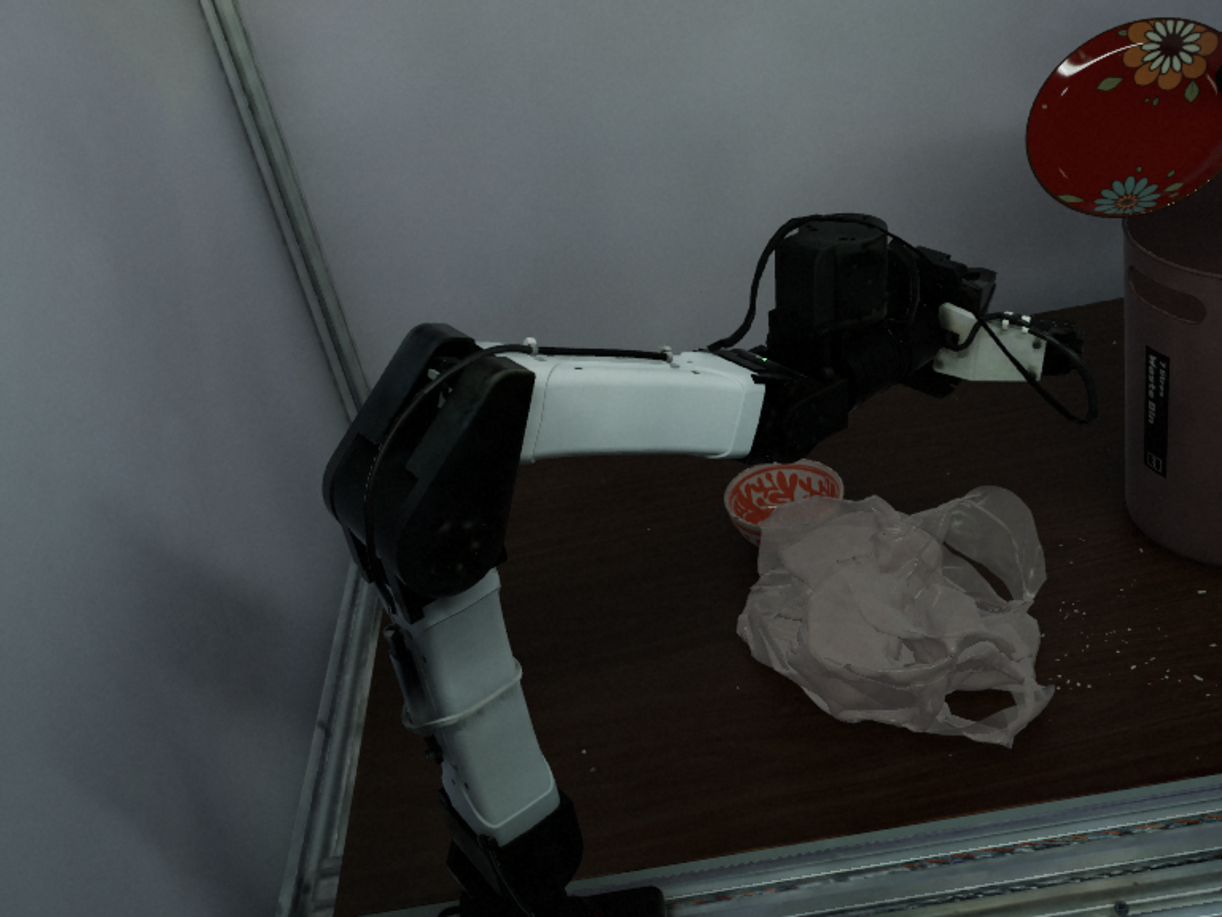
Operator: Could you tell me how far apart the red plate at pixel (1090,136) and the plastic bag at pixel (902,593) really are (m)?
Robot: 0.387 meters
Operator: Give your best guess for how wide the plastic bag is. Measure in m.
Robot: 0.246 meters
Operator: depth from camera for the red plate
Measure in m.
Robot: 0.918 meters
